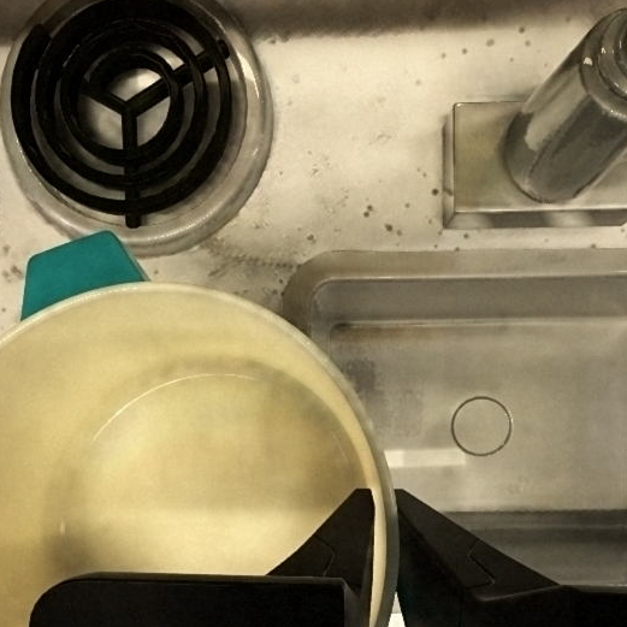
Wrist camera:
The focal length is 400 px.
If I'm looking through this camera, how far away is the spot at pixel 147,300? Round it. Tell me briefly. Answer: Close to 11 cm.
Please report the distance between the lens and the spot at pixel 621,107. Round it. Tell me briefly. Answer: Close to 16 cm.
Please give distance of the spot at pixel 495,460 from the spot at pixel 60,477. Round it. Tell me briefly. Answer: ~25 cm
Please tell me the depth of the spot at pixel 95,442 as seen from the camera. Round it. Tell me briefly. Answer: Depth: 15 cm.
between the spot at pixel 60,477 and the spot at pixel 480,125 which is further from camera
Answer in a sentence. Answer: The spot at pixel 480,125 is further away.
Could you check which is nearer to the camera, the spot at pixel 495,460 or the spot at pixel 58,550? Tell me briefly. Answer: The spot at pixel 58,550, it seems.
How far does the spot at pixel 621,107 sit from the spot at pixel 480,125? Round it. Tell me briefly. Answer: Roughly 7 cm.
